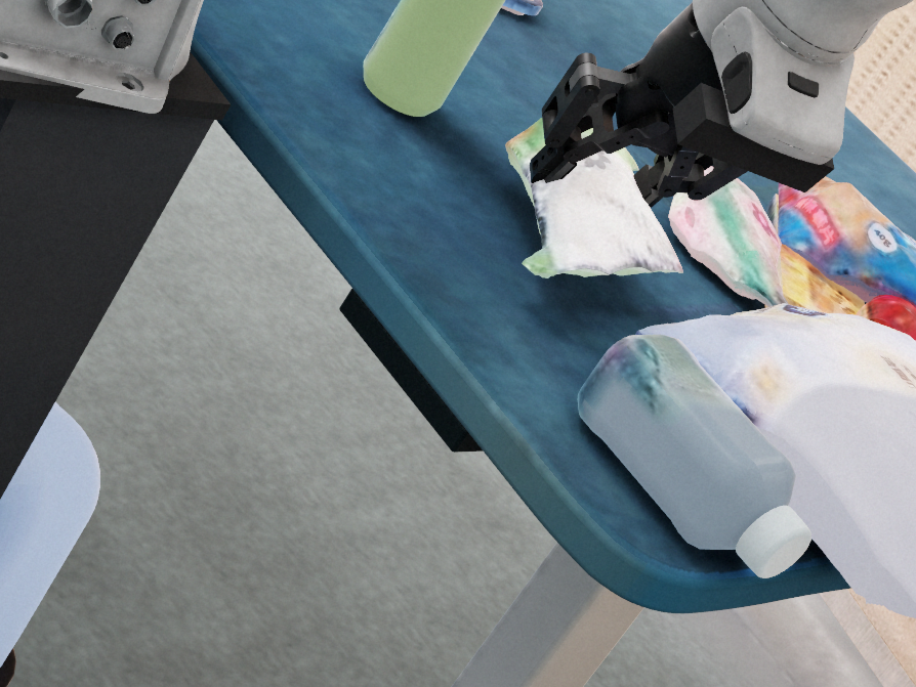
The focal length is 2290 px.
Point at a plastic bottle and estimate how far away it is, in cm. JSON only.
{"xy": [634, 378], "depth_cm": 121.6}
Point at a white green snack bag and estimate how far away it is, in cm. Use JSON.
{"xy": [622, 231], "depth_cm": 135.6}
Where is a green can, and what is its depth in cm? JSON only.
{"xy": [404, 57], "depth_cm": 142.6}
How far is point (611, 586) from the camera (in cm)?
118.3
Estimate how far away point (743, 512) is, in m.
1.179
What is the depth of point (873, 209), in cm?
154.2
